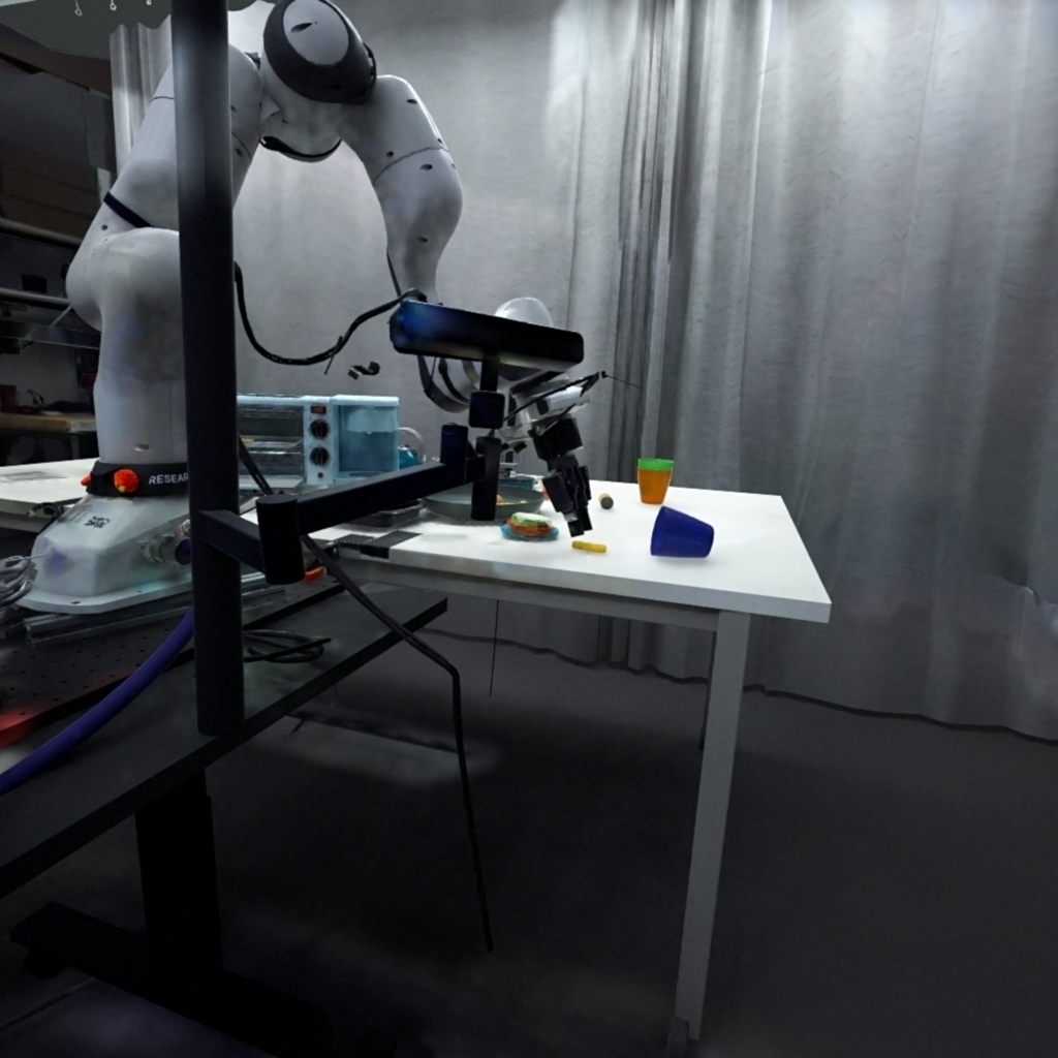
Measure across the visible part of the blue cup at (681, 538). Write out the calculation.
Real size ~ 6.6 cm
Edge pixels: (675, 557), (689, 515)
Apparent size = sqrt((689 - 675)**2 + (557 - 515)**2) = 44 px
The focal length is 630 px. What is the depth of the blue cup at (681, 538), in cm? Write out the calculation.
Distance from the camera = focal length * real size / apparent size = 630 * 6.6 / 44 = 94.5 cm
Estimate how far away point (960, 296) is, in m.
1.772
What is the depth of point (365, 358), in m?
2.447
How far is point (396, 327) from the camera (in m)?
0.516
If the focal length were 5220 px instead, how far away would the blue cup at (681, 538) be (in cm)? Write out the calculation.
Distance from the camera = focal length * real size / apparent size = 5220 * 6.6 / 44 = 783.0 cm
